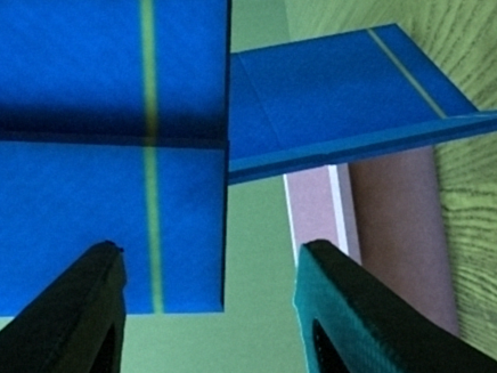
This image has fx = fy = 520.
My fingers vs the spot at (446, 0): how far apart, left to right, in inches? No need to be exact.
6 in to the right
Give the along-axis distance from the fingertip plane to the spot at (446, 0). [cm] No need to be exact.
around 23 cm
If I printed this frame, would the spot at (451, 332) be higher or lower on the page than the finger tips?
lower
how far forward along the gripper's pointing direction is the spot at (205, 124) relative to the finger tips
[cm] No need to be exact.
around 2 cm
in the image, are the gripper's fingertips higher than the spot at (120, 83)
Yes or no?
no
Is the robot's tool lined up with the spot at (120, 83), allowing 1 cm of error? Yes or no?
no
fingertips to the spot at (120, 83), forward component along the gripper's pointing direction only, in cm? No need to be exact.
around 2 cm
